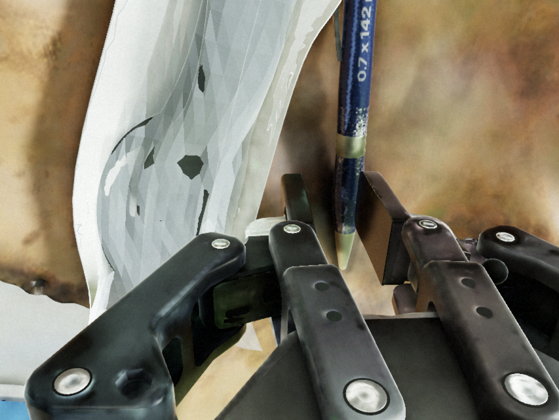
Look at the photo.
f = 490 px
camera-nearest of the round container near (9, 391) and the blue pen near (352, 152) = blue pen
lens-to-pixel (35, 7) distance (mm) = 112
pixel (380, 382) depth (from camera) (mm) = 76
camera-to-pixel (76, 355) distance (mm) = 85
